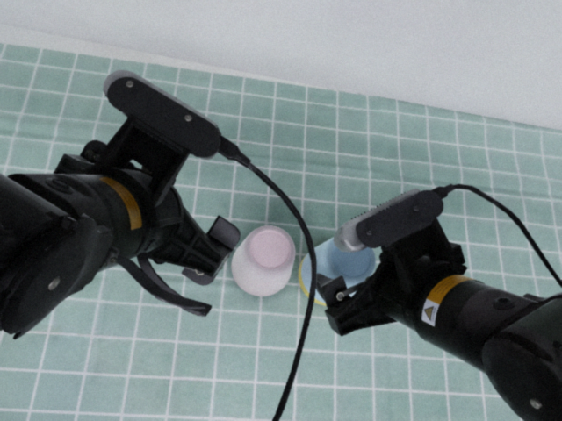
The pink cup near [267, 275] is how far from the camera?
Answer:
46.5 centimetres.
What is the direct line distance between the pink cup near [267, 275] and point [494, 127]?
Answer:
45.4 centimetres.
What's the distance to point [302, 293] from the camera position?
Answer:
54.4 centimetres.
Say which is more distant from the camera: point [494, 127] or point [64, 140].
Answer:
Point [494, 127].
From this vantage point, how far off is point [427, 98]?
Answer:
65.9 centimetres.
Estimate the camera's range to point [212, 315].
Answer:
51.8 centimetres.
Tell me the distance from the viewpoint to point [67, 43].
Answer:
61.6 centimetres.
